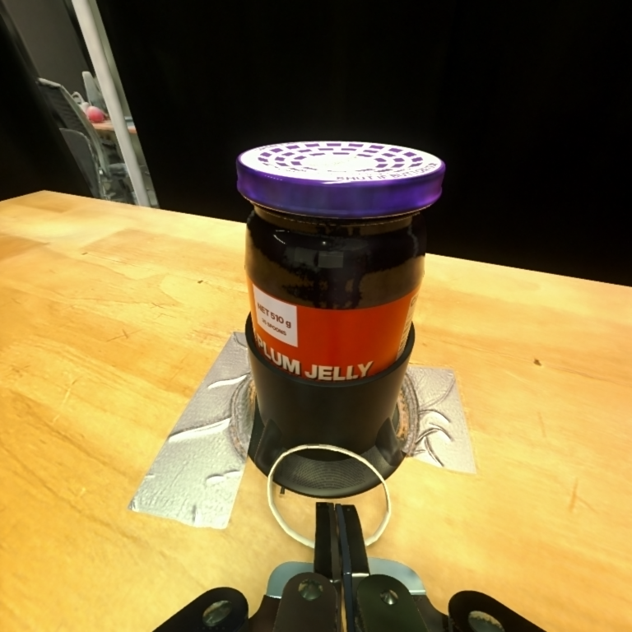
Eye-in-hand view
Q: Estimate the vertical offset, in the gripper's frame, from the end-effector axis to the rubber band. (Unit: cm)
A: up 1.9
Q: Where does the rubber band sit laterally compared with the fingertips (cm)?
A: right 0.9
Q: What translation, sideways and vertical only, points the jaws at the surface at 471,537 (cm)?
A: right 6.1 / down 1.6
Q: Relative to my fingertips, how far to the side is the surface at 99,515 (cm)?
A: left 10.6
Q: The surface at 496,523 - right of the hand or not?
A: yes
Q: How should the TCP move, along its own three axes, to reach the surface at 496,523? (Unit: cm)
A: right 7.5 / down 1.2 / forward 2.6
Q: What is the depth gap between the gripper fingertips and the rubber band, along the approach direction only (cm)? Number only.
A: 2.1
